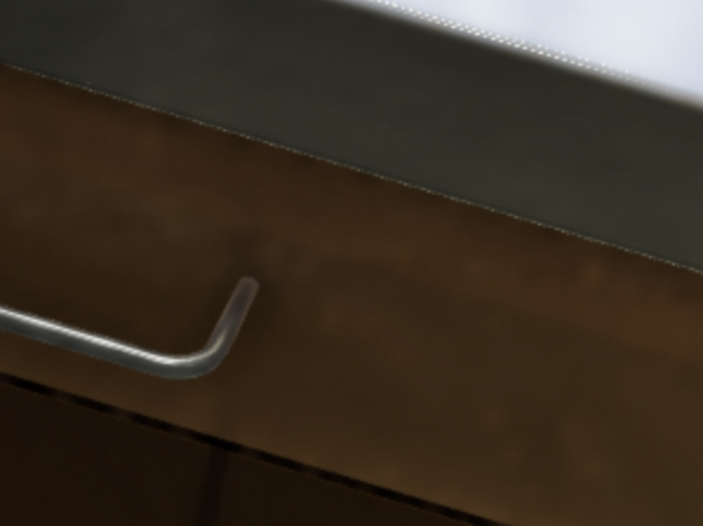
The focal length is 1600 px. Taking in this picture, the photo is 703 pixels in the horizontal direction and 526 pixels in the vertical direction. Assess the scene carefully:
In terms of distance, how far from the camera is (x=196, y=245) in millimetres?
384

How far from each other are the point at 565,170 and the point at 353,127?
0.142 ft

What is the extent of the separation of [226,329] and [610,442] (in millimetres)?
98

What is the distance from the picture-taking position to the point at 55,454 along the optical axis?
438mm

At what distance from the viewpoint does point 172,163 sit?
0.371 metres

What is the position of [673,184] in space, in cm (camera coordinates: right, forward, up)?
(6.4, 31.1, 1.5)

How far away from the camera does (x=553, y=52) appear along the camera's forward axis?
30.3 cm

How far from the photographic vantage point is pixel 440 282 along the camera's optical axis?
1.223ft

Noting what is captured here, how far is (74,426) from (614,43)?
193 millimetres

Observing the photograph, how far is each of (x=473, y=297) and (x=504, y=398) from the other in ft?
0.101

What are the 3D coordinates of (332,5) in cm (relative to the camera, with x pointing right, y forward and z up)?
(-0.4, 30.6, 4.9)

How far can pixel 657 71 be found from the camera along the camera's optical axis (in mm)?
304

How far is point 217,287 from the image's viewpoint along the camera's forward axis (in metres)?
0.390

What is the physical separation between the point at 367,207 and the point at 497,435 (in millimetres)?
71

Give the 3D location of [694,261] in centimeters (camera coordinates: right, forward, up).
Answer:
(7.0, 32.1, 0.0)

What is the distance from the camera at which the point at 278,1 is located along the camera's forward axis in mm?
309

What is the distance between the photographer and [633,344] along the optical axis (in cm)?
37.0
